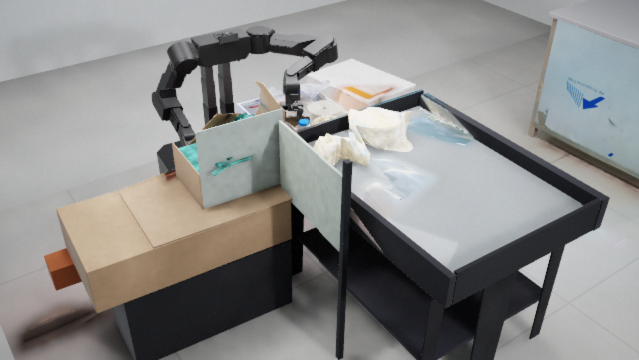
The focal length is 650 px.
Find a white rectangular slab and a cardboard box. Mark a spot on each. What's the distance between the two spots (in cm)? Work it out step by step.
White rectangular slab: pixel (354, 71), depth ≈ 451.4 cm
Cardboard box: pixel (221, 127), depth ≈ 252.7 cm
Offset across the image ≈ 83.2 cm
Depth offset = 451.4 − 252.7 = 198.7 cm
Distance = √(offset across the image² + depth offset²) = √(83.2² + 198.7²) = 215.4 cm
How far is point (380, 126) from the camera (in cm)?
287.6
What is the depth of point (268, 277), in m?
2.910
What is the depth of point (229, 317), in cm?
290.2
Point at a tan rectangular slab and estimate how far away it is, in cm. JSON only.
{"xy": [161, 200], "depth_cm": 272.8}
